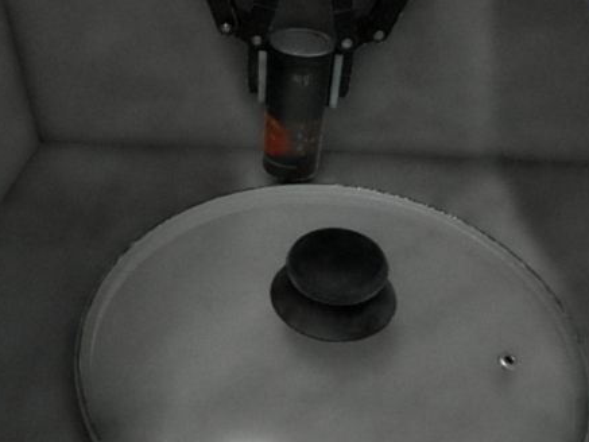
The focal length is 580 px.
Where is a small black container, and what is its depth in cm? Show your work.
Location: (286, 97)
Endpoints: (265, 108), (324, 116)
Apparent size = √((324 - 265)² + (116 - 108)²) = 60 px
Real size ≈ 3.8 cm
Distance from the camera = focal length × real size / apparent size = 580 × 3.8 / 60 = 36.7 cm
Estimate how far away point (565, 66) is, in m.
0.391
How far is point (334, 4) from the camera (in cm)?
32.7
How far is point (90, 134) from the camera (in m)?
0.436
